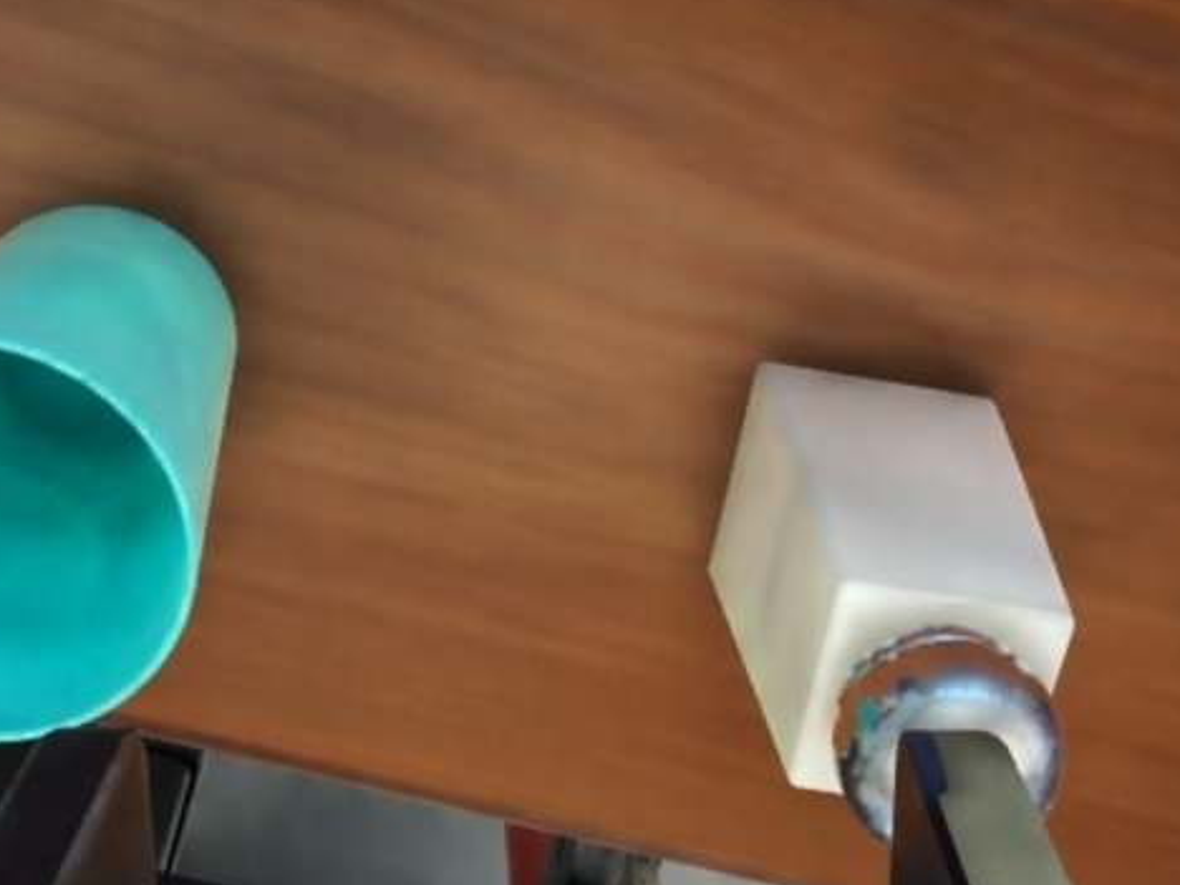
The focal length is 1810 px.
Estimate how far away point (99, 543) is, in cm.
23.6
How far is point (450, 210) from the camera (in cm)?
25.2
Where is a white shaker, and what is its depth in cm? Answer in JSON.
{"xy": [848, 641], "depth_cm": 20.9}
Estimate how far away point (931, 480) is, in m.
0.234
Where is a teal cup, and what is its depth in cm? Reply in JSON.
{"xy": [84, 344], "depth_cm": 19.4}
